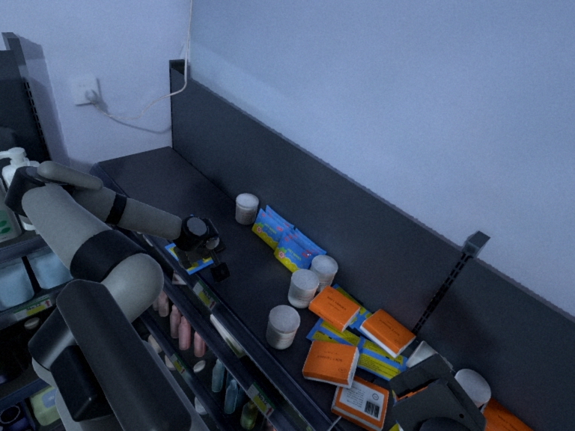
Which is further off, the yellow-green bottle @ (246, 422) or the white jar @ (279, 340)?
The yellow-green bottle

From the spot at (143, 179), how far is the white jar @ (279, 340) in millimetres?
Around 822 millimeters

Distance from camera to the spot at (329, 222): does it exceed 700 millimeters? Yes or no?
Yes

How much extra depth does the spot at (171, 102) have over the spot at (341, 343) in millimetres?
Around 526 millimeters

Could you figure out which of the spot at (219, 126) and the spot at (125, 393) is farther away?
The spot at (219, 126)

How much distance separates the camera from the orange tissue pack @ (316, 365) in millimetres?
Around 796 millimeters

